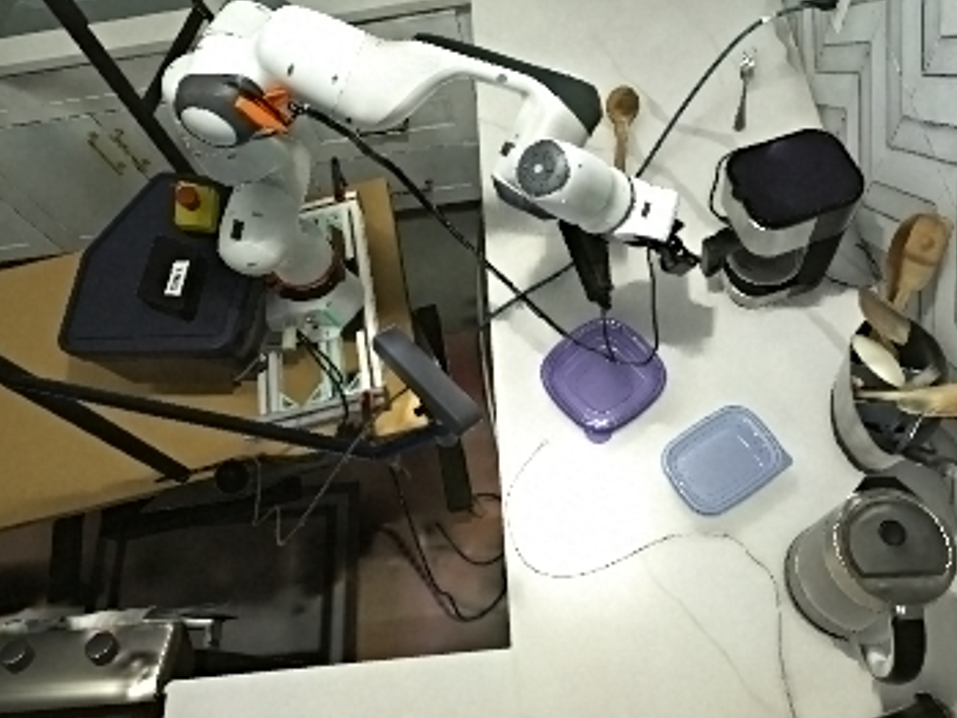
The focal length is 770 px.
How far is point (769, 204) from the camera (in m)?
1.056
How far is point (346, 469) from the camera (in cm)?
219.5
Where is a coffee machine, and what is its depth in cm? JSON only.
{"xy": [796, 206], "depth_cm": 104.8}
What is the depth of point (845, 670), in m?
1.009
